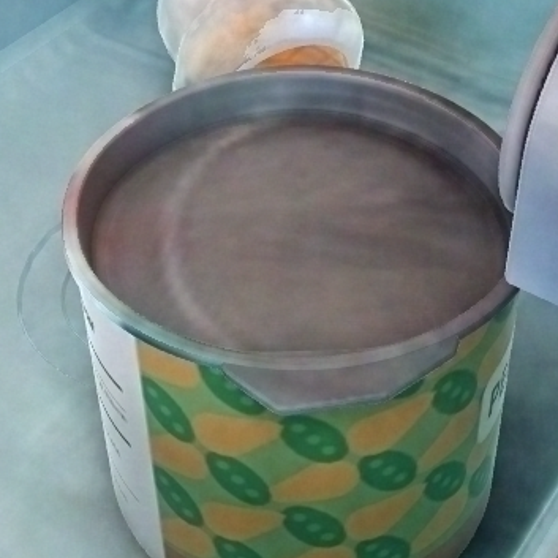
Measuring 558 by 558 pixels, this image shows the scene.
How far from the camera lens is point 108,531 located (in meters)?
0.19

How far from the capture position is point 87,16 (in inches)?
11.75

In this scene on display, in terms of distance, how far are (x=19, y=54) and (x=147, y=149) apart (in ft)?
0.39

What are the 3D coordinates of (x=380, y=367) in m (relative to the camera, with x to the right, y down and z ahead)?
(0.012, 0.010, 0.137)

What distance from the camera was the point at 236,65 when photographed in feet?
0.75

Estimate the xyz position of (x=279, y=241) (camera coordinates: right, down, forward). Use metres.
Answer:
(0.000, -0.006, 0.166)

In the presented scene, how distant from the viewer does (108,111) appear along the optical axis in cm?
27.3

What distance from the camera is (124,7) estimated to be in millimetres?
305

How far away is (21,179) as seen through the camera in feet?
0.84

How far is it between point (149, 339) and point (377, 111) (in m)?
0.06

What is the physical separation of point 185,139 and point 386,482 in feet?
0.21

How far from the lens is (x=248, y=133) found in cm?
18.6

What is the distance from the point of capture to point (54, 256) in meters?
0.24

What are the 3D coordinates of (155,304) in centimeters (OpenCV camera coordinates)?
(-1.7, 0.3, 15.8)

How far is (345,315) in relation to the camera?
6.12 inches
